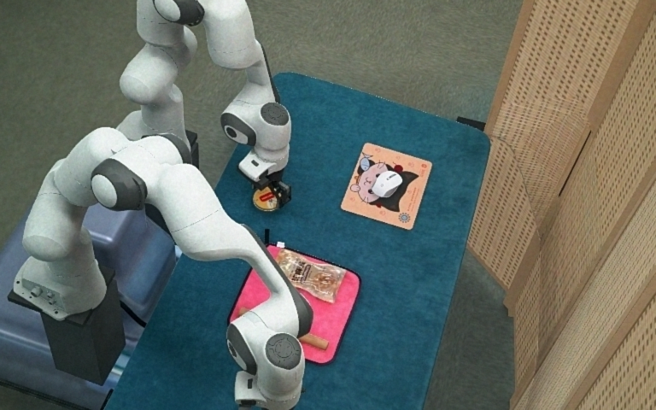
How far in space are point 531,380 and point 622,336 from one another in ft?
3.738

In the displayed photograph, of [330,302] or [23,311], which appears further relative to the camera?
[23,311]

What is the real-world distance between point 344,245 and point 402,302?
0.224 metres

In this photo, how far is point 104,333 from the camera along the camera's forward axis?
2448 mm

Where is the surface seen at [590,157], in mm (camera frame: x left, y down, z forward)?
(-715, -129, 2592)

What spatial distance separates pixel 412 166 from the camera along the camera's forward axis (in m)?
2.713

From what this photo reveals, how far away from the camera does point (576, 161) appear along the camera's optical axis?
2706 millimetres

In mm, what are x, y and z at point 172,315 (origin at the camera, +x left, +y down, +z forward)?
(383, 273, 2352)

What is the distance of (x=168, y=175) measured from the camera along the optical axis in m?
1.782

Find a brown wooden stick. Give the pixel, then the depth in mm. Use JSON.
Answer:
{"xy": [307, 339], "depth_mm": 2315}

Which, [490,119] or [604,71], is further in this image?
[490,119]

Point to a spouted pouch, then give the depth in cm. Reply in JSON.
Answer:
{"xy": [319, 283], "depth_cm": 241.6}

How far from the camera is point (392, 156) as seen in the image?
2728mm

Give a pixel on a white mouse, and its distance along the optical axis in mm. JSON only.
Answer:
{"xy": [383, 186], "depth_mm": 2622}

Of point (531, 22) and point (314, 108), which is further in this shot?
point (314, 108)

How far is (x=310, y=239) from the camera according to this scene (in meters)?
2.530

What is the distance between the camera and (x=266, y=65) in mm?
2331

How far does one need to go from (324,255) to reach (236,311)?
288 millimetres

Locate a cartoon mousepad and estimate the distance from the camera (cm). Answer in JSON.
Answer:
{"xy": [394, 207], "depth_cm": 261.8}

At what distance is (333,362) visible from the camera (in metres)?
2.315

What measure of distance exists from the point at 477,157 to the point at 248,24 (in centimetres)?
91.4
